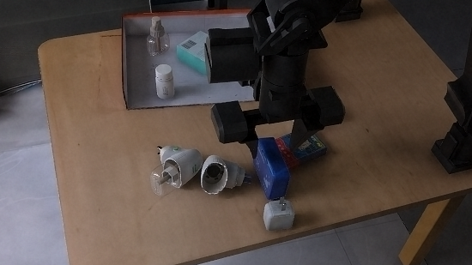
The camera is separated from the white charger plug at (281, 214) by 29.4 inches.
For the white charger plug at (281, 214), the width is 1.9 inches.
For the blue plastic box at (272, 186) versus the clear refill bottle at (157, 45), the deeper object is the clear refill bottle.
